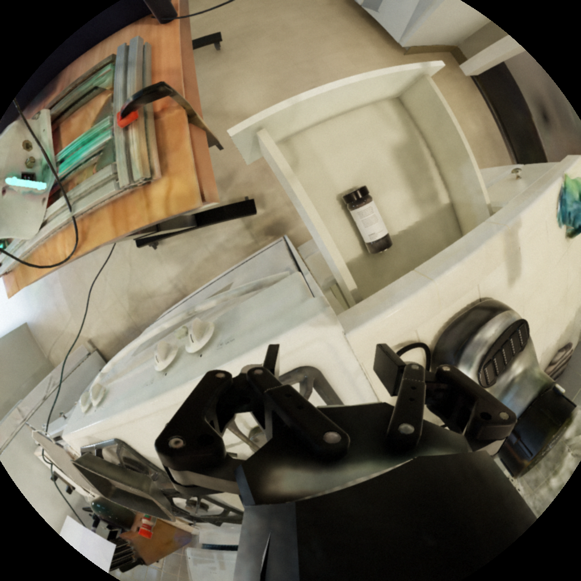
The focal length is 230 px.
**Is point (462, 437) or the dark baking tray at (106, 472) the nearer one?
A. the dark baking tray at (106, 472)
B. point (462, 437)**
B. point (462, 437)

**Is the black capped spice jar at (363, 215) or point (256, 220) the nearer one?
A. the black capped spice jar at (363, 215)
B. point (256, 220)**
A. the black capped spice jar at (363, 215)

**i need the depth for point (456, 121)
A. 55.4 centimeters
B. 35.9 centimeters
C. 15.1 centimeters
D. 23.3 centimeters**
D. 23.3 centimeters

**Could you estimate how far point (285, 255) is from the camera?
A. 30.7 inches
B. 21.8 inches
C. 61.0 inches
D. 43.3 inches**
B. 21.8 inches

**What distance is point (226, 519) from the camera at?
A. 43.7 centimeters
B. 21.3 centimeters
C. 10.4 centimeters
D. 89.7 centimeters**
A. 43.7 centimeters

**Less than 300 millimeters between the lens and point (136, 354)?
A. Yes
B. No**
B. No

